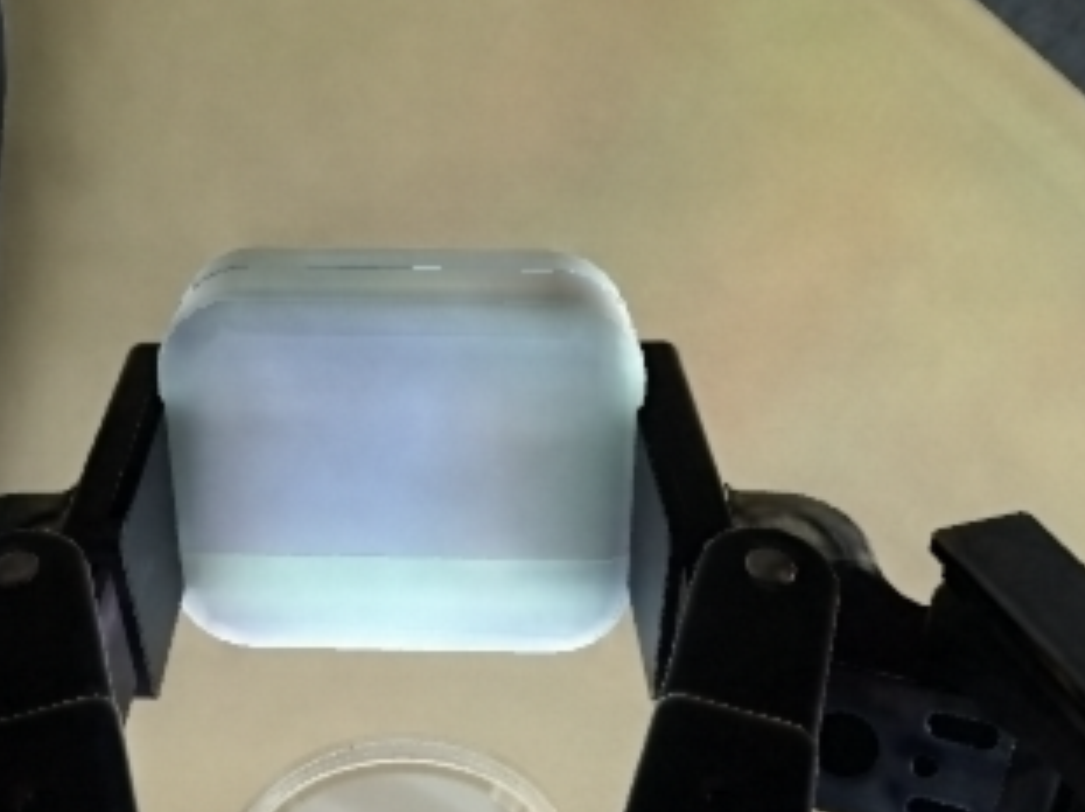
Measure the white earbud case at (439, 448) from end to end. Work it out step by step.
Physical size ≈ 5.0 cm
Opposite edges: (168, 444), (632, 452)
Size in the image = √((632 − 168)² + (452 − 444)²) = 464 px
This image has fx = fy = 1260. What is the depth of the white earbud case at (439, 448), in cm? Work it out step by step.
Depth = focal length × physical size / size in the image = 1260 × 5.0 / 464 = 13.6 cm
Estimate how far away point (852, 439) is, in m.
0.196
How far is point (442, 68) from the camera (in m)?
0.172
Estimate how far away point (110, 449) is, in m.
0.128
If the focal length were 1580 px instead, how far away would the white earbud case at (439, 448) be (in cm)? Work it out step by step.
Depth = focal length × physical size / size in the image = 1580 × 5.0 / 464 = 17.0 cm
